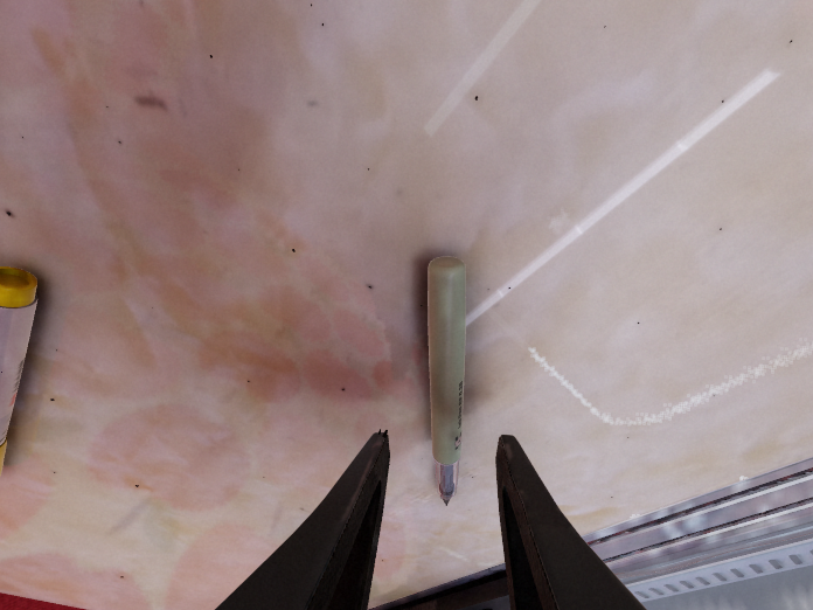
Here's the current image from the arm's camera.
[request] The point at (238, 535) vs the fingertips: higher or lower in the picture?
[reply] Lower.
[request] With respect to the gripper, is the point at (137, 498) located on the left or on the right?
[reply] Left.
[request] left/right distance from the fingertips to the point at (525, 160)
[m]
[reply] 0.019 m right.
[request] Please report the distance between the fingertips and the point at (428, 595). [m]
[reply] 0.229 m.
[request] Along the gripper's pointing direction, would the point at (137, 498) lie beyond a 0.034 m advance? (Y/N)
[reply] N.
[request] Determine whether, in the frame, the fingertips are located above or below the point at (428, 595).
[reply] Above.
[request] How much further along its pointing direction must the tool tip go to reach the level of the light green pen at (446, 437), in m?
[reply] 0.008 m.
